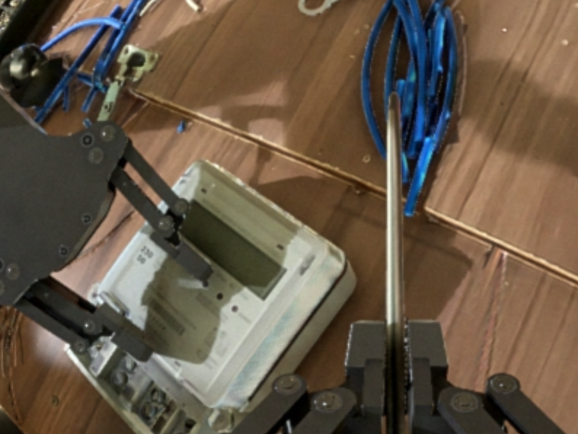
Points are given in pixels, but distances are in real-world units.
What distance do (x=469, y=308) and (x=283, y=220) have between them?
106 millimetres

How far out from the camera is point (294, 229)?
0.694 ft

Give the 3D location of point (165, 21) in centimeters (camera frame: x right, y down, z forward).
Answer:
(-10.2, -15.1, 33.9)

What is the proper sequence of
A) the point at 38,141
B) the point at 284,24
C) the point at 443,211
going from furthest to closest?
1. the point at 284,24
2. the point at 443,211
3. the point at 38,141

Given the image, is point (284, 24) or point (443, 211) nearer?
point (443, 211)

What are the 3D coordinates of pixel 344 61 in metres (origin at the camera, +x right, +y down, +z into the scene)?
(0.031, -0.094, 0.272)

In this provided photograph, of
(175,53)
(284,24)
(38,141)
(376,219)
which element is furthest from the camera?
(175,53)

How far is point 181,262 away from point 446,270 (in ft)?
0.445

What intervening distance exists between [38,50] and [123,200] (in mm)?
192

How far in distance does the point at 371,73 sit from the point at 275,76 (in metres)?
0.062

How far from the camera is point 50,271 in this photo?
17.8cm

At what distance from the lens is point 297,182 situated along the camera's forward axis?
27.9 centimetres

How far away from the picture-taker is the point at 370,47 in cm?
26.2

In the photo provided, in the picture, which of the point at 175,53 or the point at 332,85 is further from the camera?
the point at 175,53

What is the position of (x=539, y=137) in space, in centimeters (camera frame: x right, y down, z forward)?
(13.1, -4.5, 22.1)

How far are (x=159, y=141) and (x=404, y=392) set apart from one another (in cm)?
26.4

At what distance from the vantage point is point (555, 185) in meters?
0.213

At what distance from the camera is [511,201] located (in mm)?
221

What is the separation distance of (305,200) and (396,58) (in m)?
0.098

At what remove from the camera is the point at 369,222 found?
0.257m

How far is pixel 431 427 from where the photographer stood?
0.085 m

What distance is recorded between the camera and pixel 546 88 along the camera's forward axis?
224mm

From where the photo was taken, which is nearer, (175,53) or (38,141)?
(38,141)
